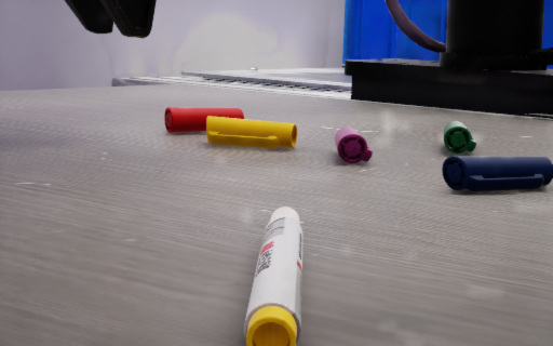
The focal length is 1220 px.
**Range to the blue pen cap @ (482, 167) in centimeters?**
43.1 cm

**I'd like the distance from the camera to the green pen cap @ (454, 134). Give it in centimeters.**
54.1 cm

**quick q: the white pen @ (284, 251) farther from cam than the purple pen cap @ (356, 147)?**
no

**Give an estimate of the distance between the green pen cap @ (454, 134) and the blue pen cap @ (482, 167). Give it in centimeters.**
11.1 cm

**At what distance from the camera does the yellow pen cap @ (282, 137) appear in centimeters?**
53.7 cm

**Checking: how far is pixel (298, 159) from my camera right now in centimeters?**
50.8 cm

